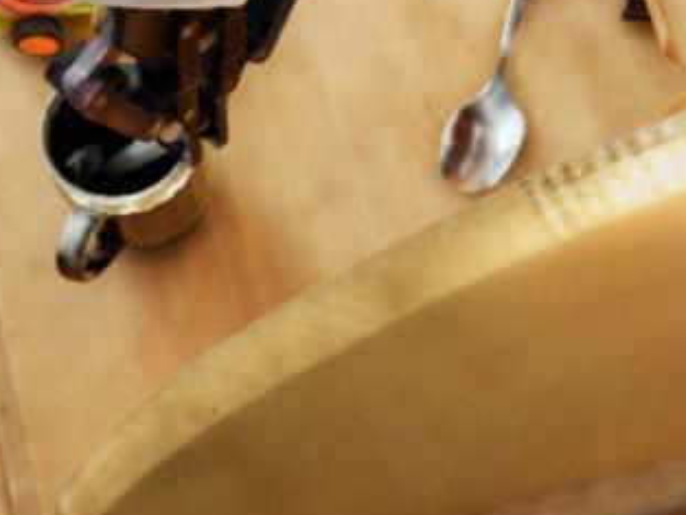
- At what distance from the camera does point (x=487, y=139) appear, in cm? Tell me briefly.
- Approximately 97 centimetres.
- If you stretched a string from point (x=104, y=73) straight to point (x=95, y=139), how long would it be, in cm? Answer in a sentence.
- It comes to 19 centimetres.
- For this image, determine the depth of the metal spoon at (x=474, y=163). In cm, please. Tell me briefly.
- 96 centimetres or so.
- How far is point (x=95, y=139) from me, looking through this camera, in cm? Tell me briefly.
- About 96 centimetres from the camera.
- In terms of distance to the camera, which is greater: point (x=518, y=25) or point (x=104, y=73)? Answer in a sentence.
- Point (x=518, y=25) is the more distant one.
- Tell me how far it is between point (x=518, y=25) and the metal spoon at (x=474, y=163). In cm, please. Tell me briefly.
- Somewhere around 8 centimetres.
